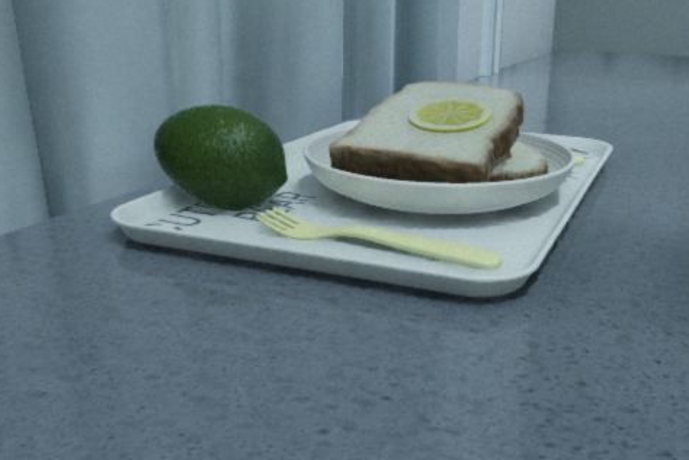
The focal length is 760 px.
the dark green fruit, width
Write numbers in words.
eighty millimetres
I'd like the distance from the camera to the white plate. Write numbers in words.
four hundred sixty-six millimetres
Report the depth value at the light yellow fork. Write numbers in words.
four hundred twenty-one millimetres
